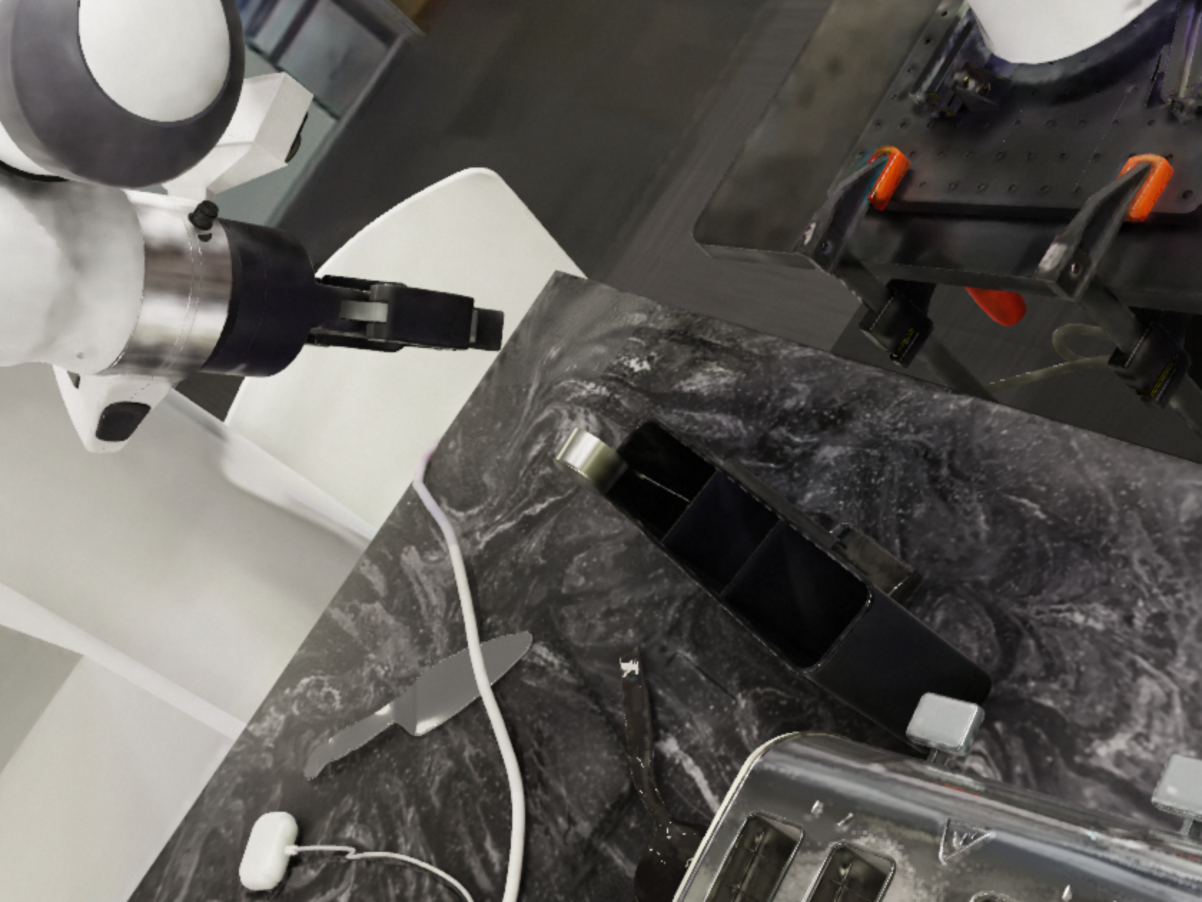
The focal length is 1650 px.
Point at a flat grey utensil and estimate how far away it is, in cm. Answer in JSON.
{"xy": [440, 700], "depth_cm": 123.2}
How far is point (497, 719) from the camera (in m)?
1.16
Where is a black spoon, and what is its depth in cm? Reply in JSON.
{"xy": [668, 859], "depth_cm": 98.1}
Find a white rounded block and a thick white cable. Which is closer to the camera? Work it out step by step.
White rounded block: at (281, 838), depth ≈ 125.9 cm
Thick white cable: at (507, 755), depth ≈ 113.2 cm
Compare the depths: 113.2 < 125.9
Answer: thick white cable
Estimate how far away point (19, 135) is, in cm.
63.5
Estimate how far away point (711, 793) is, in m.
0.99
